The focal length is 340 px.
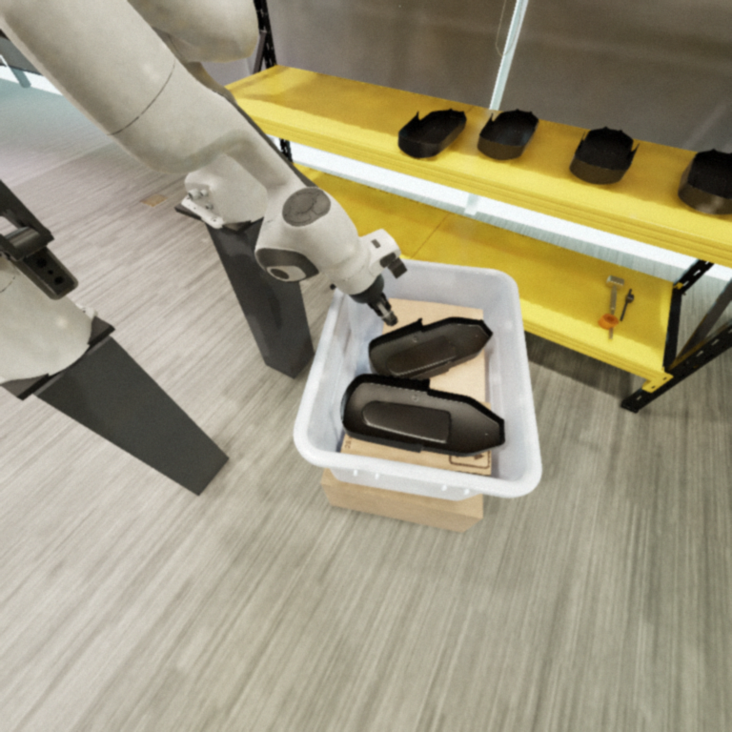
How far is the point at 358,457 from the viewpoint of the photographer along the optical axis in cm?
58.8

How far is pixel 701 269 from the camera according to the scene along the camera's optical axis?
1.21 m

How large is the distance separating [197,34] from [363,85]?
1.06 meters

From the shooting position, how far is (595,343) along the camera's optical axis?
1.11 meters

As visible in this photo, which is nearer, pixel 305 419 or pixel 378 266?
pixel 378 266

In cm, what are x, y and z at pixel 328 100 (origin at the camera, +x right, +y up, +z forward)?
(-14.1, 99.1, 125.1)

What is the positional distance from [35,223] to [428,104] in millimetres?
1418

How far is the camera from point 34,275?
0.749ft

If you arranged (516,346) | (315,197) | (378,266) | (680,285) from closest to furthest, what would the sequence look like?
(315,197) → (378,266) → (516,346) → (680,285)

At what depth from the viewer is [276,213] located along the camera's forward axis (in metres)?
0.54

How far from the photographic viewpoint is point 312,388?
0.66 meters

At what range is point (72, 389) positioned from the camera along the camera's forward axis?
0.58m

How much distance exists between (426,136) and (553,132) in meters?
0.42

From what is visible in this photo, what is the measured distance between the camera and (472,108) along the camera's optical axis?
120.9 cm

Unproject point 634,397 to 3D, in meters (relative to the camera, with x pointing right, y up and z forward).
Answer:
(0.941, -0.112, 1.175)

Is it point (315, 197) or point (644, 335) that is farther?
point (644, 335)

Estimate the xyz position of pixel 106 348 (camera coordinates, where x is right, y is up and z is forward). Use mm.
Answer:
(-466, 32, 601)

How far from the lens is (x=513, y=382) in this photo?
70.9 cm

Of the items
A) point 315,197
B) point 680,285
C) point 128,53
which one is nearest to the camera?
point 128,53

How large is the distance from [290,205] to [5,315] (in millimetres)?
429

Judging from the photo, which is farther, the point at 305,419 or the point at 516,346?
the point at 516,346

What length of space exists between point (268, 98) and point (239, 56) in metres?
0.86

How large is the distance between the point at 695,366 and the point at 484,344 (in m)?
0.74
